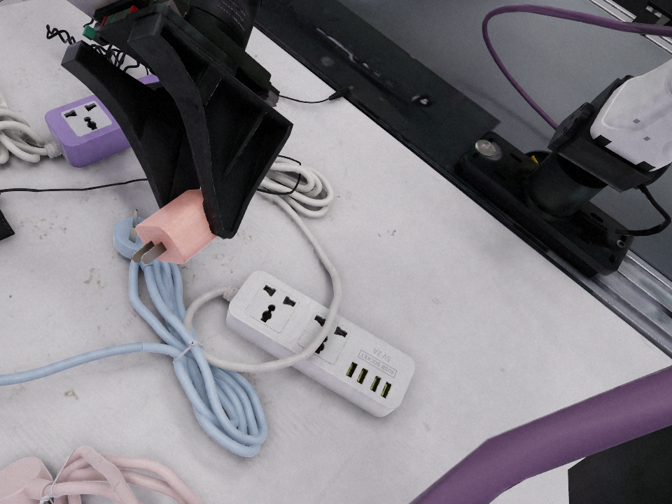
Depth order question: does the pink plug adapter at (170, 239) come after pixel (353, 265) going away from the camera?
No

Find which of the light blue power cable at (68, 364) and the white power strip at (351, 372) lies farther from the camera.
white power strip

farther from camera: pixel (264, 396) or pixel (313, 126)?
pixel (313, 126)

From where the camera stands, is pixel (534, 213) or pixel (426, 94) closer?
pixel (534, 213)

